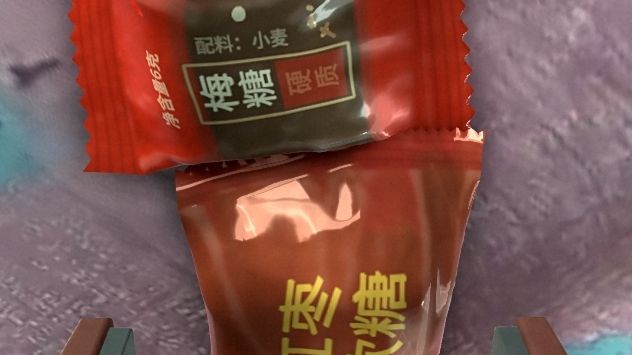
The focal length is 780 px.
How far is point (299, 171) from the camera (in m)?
0.124
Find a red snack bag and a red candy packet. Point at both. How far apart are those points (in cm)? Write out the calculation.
Red snack bag: at (326, 338), depth ~ 12.3 cm
Red candy packet: at (327, 25), depth ~ 11.2 cm
Difference across the image ~ 4.7 cm
Depth difference = 12.3 - 11.2 = 1.1 cm
Distance = sqrt(difference across the image**2 + depth difference**2) = sqrt(4.7**2 + 1.1**2) = 4.8 cm
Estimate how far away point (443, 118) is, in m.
0.124
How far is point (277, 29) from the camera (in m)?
0.111
